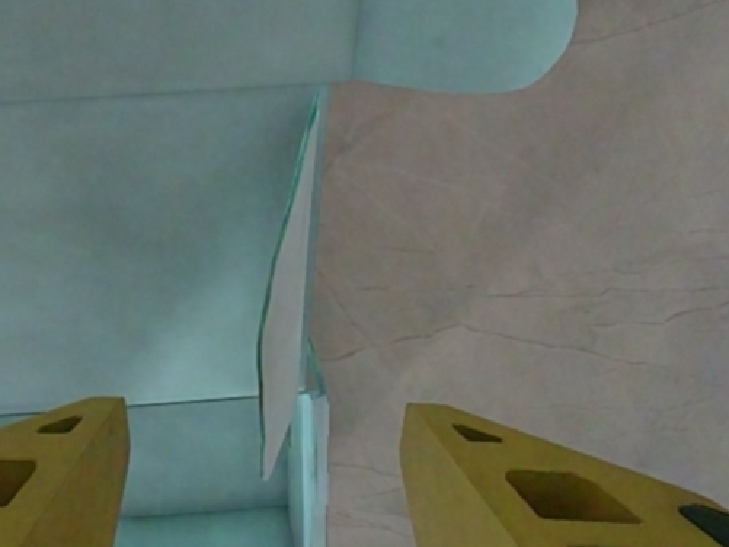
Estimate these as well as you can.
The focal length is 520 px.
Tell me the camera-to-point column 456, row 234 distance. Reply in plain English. The camera is 0.214 m from point column 456, row 234.
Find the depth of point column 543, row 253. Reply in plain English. Approximately 0.230 m.
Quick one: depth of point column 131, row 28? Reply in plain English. Around 0.076 m.
